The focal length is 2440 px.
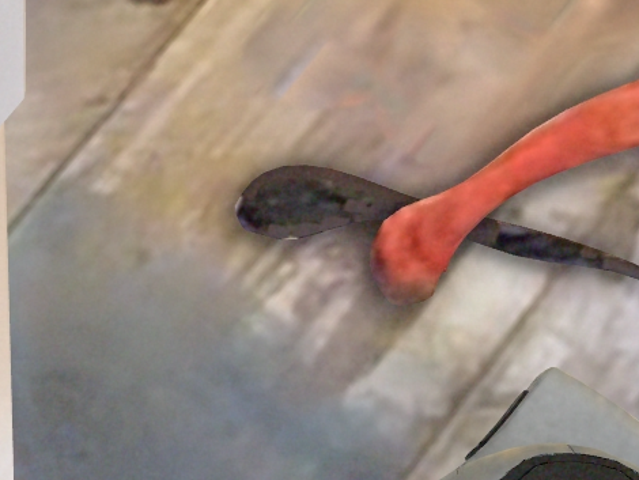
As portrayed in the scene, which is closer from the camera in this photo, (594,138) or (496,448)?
(496,448)

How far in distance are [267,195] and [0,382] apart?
660mm

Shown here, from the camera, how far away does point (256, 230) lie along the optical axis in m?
0.92

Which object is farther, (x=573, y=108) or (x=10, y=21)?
(x=573, y=108)

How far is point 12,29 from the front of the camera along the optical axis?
15.5cm

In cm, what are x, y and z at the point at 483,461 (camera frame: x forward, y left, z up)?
(64.2, -4.3, -5.8)

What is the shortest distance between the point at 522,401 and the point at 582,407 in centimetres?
2.0

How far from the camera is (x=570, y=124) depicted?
0.94 metres

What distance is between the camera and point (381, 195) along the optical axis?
0.93 meters

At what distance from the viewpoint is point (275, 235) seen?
3.020ft

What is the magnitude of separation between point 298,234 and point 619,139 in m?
0.13

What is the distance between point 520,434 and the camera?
0.76m

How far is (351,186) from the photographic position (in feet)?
3.04

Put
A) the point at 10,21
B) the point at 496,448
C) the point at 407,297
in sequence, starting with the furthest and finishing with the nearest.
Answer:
1. the point at 407,297
2. the point at 496,448
3. the point at 10,21

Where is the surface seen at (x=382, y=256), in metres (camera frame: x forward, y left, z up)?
(0.913, -0.024, -0.006)

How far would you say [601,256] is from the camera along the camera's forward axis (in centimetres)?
93.4

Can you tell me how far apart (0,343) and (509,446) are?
0.53 meters
